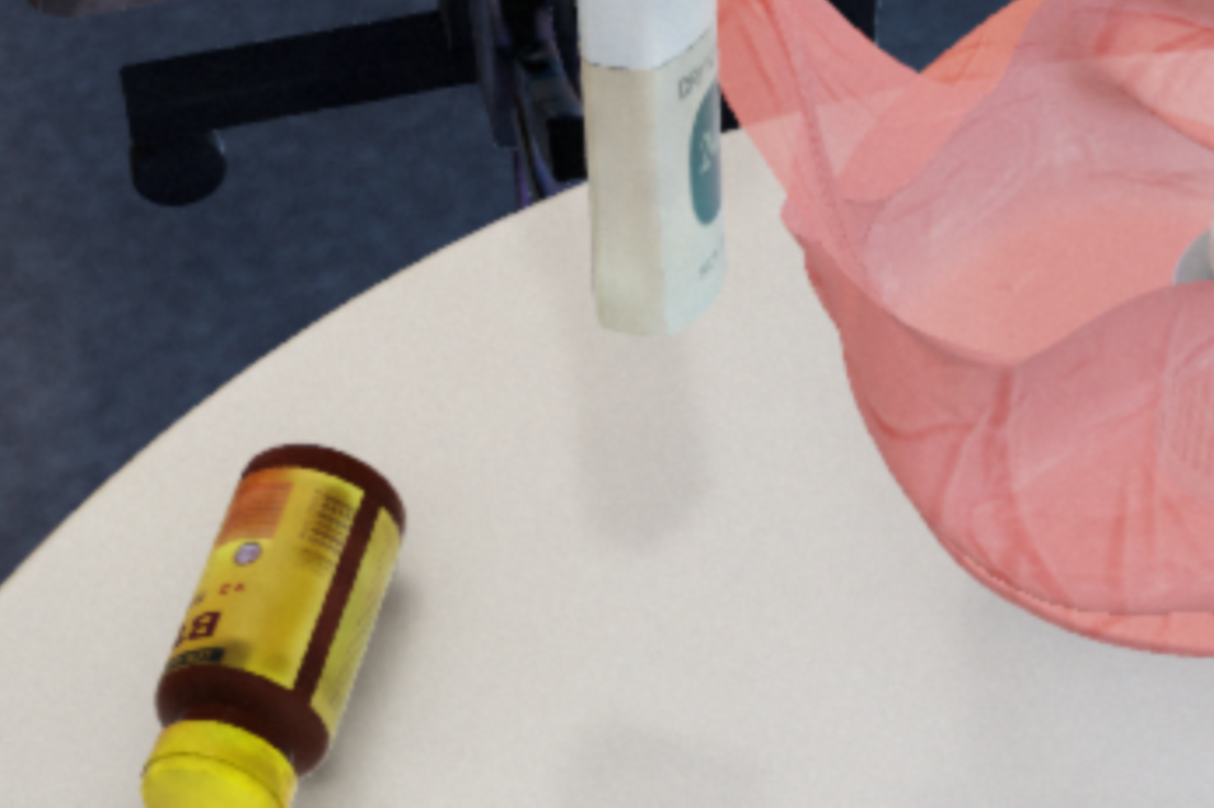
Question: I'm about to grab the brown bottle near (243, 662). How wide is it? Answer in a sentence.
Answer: The true width of the brown bottle near (243, 662) is 4.9 cm.

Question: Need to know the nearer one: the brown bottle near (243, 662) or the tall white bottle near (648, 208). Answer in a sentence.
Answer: Comparing the brown bottle near (243, 662) with the tall white bottle near (648, 208), the nearer to the camera is the tall white bottle.

